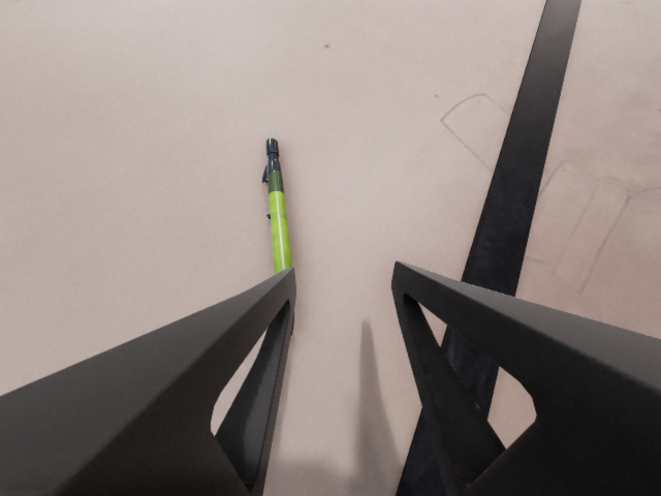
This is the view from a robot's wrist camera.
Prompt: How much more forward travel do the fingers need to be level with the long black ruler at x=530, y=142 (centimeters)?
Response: Looks like 10.5 cm.

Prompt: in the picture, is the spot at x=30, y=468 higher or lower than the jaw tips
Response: In the picture, the spot at x=30, y=468 appears lower than the jaw tips.

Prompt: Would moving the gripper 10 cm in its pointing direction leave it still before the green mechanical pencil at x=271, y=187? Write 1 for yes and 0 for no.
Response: 0

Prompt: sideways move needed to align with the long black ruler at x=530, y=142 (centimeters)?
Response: 15.2 cm right, approximately.

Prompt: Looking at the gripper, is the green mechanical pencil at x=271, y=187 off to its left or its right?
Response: For the green mechanical pencil at x=271, y=187, it's left.

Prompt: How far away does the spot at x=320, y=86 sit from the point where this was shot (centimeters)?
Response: 18.9 cm.

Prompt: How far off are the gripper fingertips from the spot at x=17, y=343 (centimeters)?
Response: roughly 21.9 cm

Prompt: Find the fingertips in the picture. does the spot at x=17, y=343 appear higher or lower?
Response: In the picture, the spot at x=17, y=343 appears lower than the fingertips.

